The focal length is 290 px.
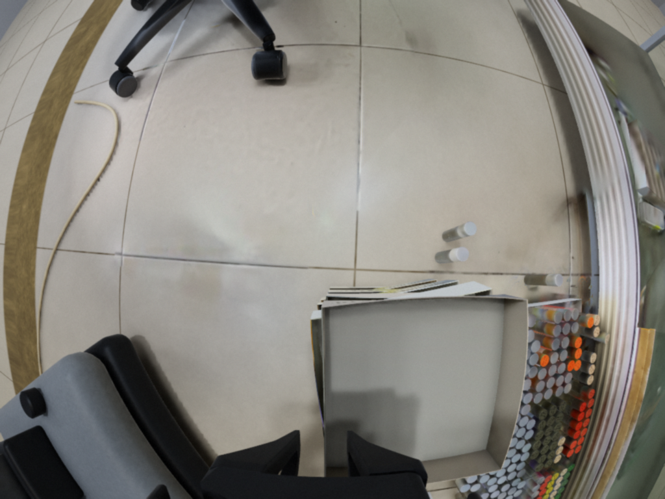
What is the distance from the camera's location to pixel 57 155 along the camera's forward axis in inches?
17.18

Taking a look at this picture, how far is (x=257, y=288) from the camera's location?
1.332 feet

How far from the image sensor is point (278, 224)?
413mm

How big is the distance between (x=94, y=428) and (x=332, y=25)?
0.757 m

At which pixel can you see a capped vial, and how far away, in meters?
(459, 233), 0.343 meters

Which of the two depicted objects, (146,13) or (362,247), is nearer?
(362,247)

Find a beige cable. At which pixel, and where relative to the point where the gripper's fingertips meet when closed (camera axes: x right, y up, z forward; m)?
[117,123], offset (-0.432, 0.366, 0.286)

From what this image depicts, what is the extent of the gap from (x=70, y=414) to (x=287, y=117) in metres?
0.538

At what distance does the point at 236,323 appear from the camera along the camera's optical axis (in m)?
0.402

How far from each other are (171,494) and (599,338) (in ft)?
2.226

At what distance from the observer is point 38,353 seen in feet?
1.284

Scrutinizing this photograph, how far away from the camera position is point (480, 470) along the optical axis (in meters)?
0.162

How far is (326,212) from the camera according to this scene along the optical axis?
413mm

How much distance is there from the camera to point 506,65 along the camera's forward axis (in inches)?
17.09

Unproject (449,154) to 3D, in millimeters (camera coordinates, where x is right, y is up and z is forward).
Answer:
(189, 153, 418)

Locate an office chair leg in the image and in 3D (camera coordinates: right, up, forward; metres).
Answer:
[274,63], at (-0.093, 0.296, 0.385)

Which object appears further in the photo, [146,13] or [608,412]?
[146,13]

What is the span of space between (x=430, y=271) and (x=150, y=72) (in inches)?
26.57

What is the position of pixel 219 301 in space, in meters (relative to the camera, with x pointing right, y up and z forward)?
(-0.170, -0.079, 0.405)

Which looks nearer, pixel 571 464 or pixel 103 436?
pixel 103 436
